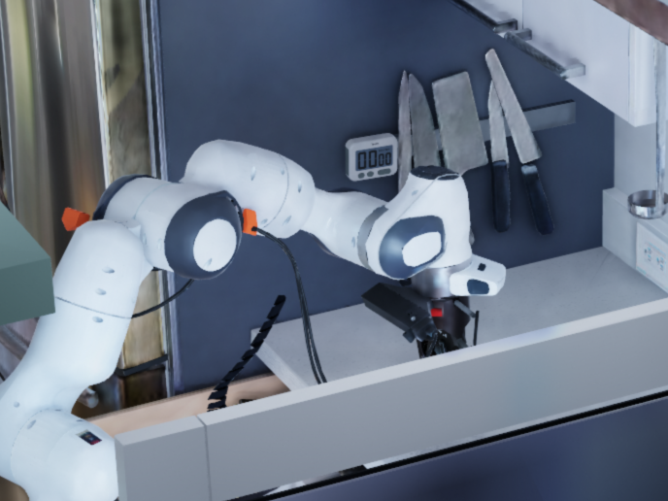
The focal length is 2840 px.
Question: what's the real distance the carving knife at (498, 171) to the point at (254, 263)
a: 0.8 m
b: 0.2 m
c: 0.4 m
d: 1.4 m
Answer: c: 0.4 m

Question: Not the pixel distance, the real one: how far is the white timer at (368, 164) from the cleaver at (463, 155)?
a: 0.7 m
b: 0.1 m
c: 0.2 m
d: 0.3 m
Answer: c: 0.2 m

Question: between the hanging ladle at (655, 199) and the carving knife at (498, 171) which is further from camera
a: the hanging ladle
b: the carving knife
Answer: b: the carving knife

